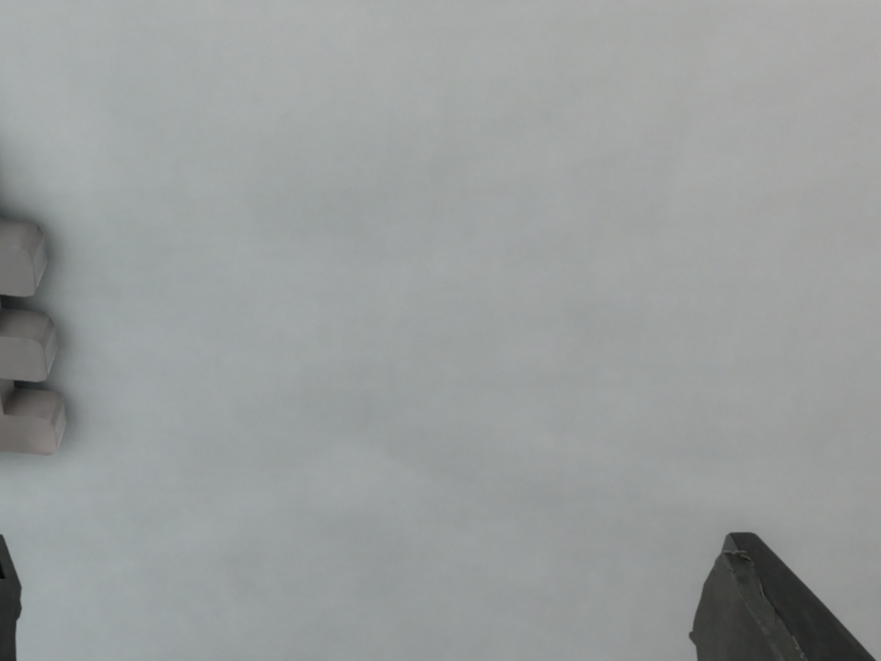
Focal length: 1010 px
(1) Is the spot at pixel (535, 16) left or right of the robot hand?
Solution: right
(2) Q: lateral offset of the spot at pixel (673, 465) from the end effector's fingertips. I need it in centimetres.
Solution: right: 4.3
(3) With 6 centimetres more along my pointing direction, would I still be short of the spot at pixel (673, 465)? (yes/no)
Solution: No.
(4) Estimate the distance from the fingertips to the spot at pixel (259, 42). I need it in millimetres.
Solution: 54
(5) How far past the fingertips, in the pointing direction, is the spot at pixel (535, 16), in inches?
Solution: 1.3
